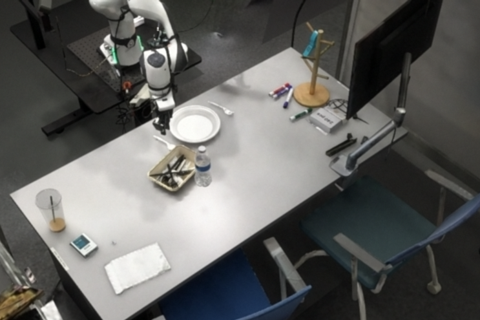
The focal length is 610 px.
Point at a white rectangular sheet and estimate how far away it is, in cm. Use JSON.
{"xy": [149, 267], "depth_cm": 221.7}
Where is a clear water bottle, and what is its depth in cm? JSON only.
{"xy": [205, 167], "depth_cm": 236.6}
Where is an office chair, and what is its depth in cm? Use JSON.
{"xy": [371, 231], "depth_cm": 267.0}
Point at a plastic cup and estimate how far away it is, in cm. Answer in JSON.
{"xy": [57, 221], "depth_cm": 226.7}
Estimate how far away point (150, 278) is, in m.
2.194
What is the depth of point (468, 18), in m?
2.787
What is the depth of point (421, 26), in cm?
246.4
